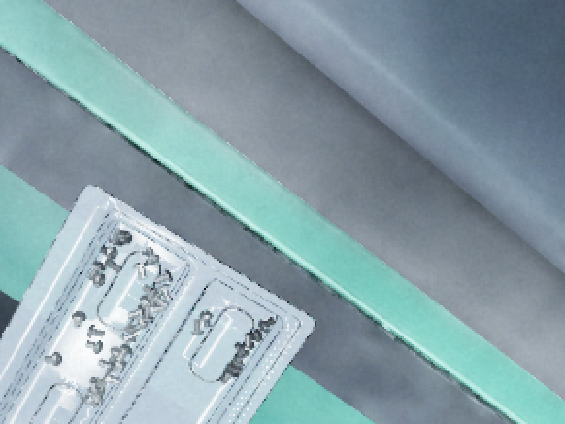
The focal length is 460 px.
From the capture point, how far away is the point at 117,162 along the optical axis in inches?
7.74

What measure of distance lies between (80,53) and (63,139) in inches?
1.40

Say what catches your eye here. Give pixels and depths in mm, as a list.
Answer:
- green pallet board (548, 423): 240 mm
- plastic screw tray (154, 415): 207 mm

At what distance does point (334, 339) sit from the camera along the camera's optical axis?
21.8cm

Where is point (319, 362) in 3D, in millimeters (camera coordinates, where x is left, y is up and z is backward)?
(-17, -72, -218)

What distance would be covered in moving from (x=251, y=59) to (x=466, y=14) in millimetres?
104

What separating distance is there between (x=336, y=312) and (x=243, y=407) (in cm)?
6.1

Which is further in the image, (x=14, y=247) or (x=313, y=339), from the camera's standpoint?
(x=14, y=247)

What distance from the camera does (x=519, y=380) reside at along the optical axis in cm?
23.5

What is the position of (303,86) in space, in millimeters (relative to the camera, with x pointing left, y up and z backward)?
(-7, 49, -196)

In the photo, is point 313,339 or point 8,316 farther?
point 8,316

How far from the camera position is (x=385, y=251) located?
213mm

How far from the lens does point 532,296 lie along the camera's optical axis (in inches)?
8.66

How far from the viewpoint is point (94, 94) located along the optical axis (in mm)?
195

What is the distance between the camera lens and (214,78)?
0.19 metres

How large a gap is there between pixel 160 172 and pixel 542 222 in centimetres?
14.9

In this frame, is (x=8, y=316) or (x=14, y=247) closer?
(x=8, y=316)

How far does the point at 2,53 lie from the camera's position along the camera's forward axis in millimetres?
186
